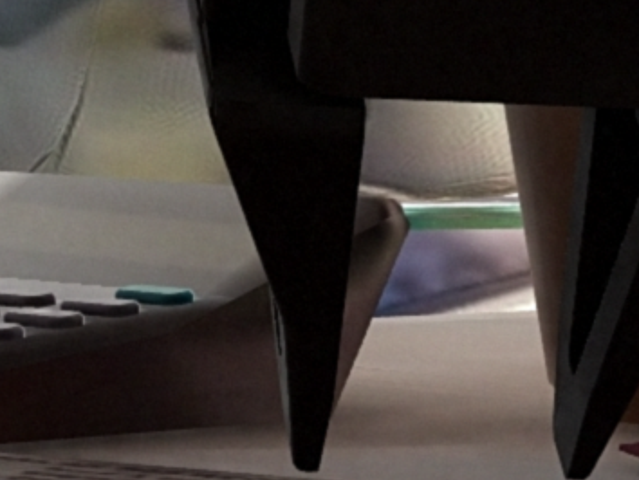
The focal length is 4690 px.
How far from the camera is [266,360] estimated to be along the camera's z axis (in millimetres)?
841

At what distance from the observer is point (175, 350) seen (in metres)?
0.82

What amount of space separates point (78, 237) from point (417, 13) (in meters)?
0.30

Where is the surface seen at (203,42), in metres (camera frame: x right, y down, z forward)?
(-0.016, -0.026, 0.626)

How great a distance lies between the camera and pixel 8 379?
31.13 inches

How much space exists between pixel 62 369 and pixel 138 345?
0.76 inches

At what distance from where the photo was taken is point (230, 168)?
2.032 ft

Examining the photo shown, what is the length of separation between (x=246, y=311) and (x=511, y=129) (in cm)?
6.7

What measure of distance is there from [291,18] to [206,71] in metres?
0.01

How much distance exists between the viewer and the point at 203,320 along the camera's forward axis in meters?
0.83

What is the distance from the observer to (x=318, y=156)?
61.8 cm

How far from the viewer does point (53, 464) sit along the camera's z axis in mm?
740

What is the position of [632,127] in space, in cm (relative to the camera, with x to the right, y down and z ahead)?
(4.5, -1.6, 67.4)

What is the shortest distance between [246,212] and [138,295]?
0.702ft

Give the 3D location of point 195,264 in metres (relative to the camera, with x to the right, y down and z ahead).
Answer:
(-0.023, 0.005, 0.872)

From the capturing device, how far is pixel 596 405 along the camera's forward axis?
662 millimetres

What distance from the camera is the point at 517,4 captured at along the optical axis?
0.61 m
